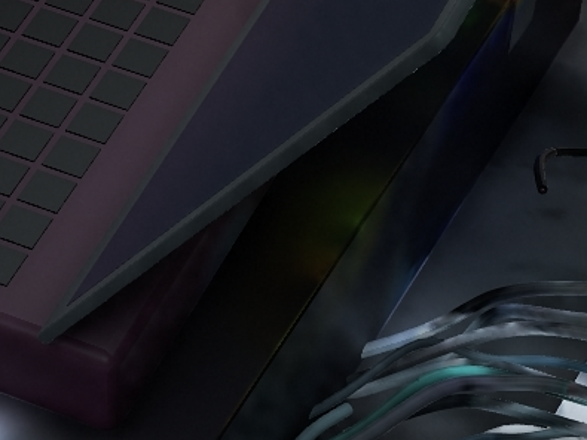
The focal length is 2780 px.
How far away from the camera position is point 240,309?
40.07 inches

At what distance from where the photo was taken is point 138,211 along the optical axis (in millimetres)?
957

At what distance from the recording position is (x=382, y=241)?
1084 mm

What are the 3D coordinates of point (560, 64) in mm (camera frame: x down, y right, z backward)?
(-69, 120, -1242)

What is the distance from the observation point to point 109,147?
3.326 ft

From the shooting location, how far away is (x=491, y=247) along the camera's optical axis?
116.7 cm

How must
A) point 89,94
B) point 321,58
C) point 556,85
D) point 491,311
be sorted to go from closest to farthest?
point 321,58
point 89,94
point 491,311
point 556,85

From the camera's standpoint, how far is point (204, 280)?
1012 mm

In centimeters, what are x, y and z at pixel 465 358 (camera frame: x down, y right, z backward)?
(5.5, 6.8, -109.8)

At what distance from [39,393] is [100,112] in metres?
0.11

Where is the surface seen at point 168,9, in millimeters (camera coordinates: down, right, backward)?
(-80, -48, -1064)

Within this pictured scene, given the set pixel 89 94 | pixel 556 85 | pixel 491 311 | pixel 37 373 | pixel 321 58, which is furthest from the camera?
pixel 556 85

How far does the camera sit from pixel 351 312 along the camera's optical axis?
1.08 meters

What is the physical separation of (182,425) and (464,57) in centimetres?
21.8

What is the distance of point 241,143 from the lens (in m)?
0.89

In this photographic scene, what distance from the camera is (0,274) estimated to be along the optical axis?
97.0 centimetres

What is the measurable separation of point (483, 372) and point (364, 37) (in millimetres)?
267

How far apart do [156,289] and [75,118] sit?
0.285ft

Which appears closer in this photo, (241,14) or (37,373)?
(37,373)

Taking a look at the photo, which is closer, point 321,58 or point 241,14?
point 321,58

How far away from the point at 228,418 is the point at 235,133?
0.12 m

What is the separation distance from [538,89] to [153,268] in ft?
1.02
